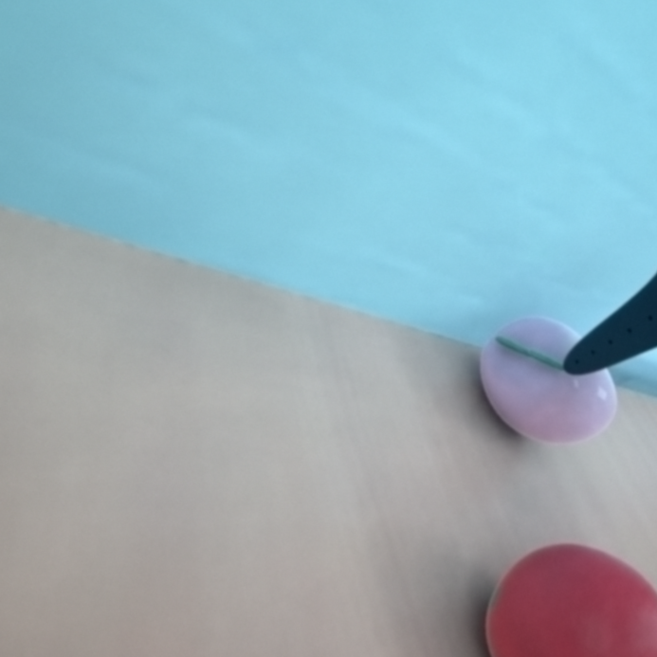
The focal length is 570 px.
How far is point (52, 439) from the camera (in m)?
0.137
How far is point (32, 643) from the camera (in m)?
0.110
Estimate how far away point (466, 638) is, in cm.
17.9
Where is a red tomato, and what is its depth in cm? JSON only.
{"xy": [568, 615], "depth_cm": 15.8}
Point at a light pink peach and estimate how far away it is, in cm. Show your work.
Location: (527, 398)
Endpoints: (501, 327), (589, 438)
Span in pixels = √((589 - 501)² + (438 - 327)²) = 142 px
Real span ≈ 6.5 cm
Depth = focal length × real span / span in pixels = 570 × 6.5 / 142 = 26.1 cm
